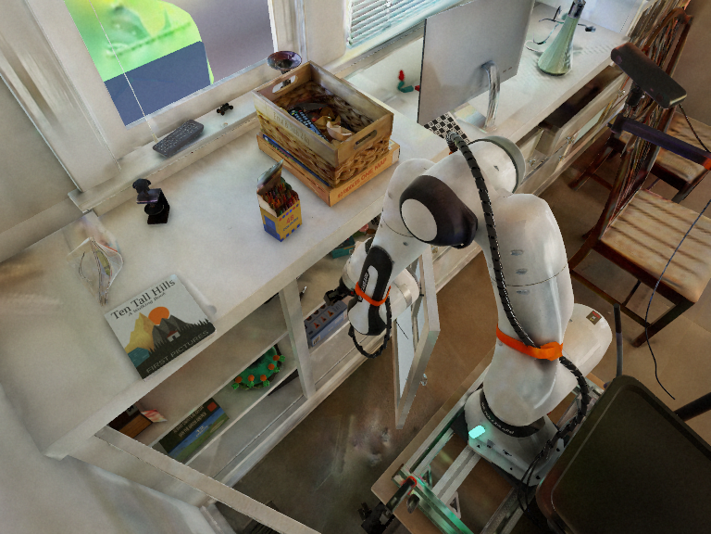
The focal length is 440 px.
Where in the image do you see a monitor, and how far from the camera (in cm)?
(455,57), 134.8 cm

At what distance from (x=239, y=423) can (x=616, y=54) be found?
167.8 centimetres

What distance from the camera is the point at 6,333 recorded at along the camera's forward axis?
2.962 feet

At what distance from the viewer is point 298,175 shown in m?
1.145

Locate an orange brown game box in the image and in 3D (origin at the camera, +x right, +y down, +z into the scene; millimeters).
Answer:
(347,191), at (-20, -191, 1117)

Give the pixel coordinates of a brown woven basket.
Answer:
(275, 124)

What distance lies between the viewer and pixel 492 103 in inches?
59.36

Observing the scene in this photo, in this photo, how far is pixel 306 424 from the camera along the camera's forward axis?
186.1cm

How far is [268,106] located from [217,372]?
739 millimetres

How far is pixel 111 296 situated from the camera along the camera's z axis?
3.133ft

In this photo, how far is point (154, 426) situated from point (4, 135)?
76.5cm

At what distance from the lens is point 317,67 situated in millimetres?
1137

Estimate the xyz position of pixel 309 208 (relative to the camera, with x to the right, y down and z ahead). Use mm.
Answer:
(-115, -147, 1104)

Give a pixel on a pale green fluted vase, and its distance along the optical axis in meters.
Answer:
(560, 66), 1.772 meters

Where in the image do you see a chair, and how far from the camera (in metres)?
[657, 230], 1.901 metres

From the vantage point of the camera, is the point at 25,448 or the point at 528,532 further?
the point at 528,532

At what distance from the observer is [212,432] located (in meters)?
1.435

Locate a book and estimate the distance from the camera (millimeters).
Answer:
[173, 328], 896 millimeters

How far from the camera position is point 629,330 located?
2.141m

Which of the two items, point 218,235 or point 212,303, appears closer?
point 212,303

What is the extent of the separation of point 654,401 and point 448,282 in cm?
142.9

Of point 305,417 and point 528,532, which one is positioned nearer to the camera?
point 528,532

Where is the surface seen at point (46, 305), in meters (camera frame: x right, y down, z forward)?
(-0.657, 0.082, 0.940)
